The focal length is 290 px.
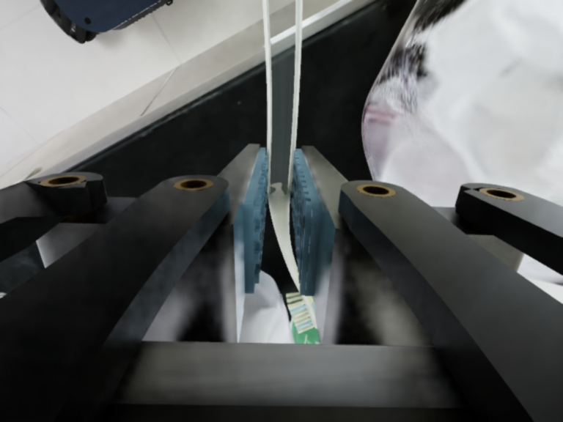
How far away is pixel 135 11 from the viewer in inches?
25.51

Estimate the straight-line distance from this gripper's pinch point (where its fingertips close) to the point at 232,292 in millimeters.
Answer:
70

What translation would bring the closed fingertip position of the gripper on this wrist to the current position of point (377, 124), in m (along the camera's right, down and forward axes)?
(0.066, -0.046, 0.084)

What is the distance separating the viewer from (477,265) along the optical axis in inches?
1.06

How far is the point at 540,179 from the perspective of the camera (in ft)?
0.391

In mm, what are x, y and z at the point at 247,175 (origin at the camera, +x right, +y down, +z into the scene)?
(-8, -9, 71)

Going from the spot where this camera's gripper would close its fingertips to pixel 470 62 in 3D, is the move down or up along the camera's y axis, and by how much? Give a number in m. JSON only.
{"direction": "up", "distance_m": 0.039}

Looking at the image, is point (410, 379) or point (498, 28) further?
point (498, 28)

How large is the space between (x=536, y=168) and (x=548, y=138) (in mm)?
18

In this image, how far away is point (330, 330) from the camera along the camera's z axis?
0.051 meters

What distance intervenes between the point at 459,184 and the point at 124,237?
16.3cm

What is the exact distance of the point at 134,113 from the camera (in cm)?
45.2

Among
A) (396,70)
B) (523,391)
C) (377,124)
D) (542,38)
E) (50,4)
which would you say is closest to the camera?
(523,391)

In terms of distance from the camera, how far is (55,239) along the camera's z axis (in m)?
0.043

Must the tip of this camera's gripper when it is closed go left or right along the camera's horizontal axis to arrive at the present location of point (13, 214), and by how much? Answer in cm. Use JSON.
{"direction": "left", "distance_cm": 3.0}

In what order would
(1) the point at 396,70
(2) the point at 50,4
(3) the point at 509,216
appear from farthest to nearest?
(2) the point at 50,4 → (1) the point at 396,70 → (3) the point at 509,216

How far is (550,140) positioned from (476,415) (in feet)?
0.407

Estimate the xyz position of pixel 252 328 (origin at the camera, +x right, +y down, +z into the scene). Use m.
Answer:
(-0.021, 0.084, 0.209)

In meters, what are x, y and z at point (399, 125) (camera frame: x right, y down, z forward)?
(0.070, -0.051, 0.174)

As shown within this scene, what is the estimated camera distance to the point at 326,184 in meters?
0.066

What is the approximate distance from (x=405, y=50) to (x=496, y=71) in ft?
0.164

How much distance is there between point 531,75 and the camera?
0.302ft

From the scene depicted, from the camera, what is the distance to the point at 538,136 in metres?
0.105

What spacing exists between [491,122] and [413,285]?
0.387 ft

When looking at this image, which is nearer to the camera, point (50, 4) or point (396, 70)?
point (396, 70)

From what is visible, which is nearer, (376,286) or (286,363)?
(286,363)

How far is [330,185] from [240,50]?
0.491 meters
